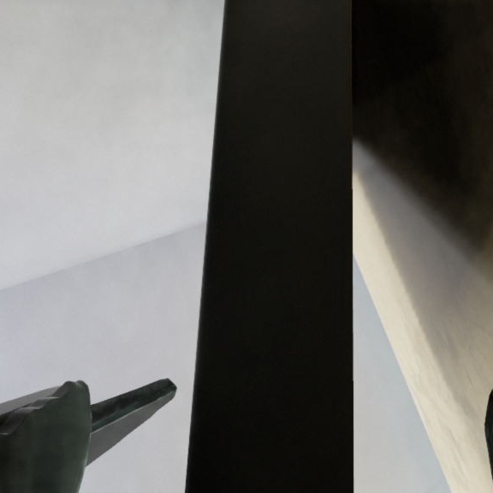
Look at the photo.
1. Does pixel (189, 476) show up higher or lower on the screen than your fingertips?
lower
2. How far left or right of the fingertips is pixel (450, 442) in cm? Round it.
10 centimetres to the right
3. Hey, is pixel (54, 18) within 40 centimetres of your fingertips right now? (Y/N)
Y
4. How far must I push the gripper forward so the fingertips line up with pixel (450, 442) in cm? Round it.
roughly 19 centimetres
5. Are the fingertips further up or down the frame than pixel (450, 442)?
up
